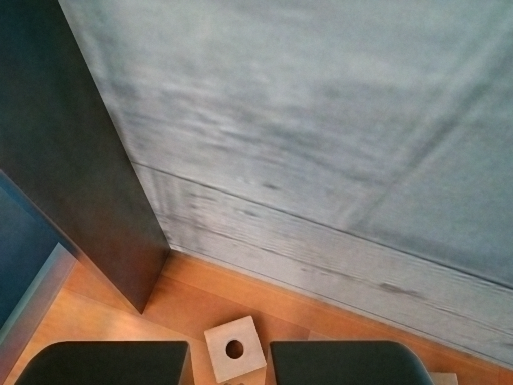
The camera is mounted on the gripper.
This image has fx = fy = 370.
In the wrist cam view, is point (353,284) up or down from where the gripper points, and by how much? Up by 0.5 inches
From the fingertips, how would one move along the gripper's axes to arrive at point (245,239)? Right by 0.2 inches, up by 1.5 inches, forward by 2.3 inches
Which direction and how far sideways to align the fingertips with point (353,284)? Right by 2.4 inches
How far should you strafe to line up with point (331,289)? Right by 2.2 inches
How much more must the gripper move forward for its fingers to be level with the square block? 2.6 inches
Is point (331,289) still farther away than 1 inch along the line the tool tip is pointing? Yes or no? Yes
